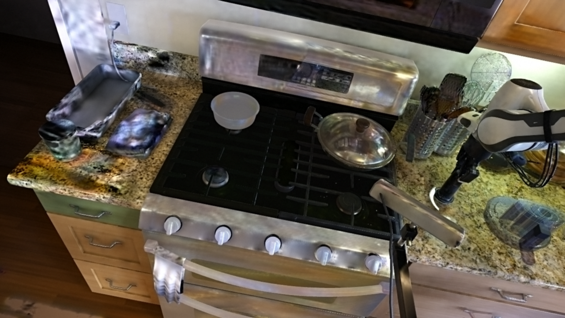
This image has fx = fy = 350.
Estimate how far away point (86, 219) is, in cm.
112.3
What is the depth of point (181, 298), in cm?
118.4
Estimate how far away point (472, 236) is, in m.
1.077
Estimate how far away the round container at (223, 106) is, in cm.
119.1
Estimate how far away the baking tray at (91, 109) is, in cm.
123.2
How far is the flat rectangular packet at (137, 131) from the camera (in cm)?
118.3
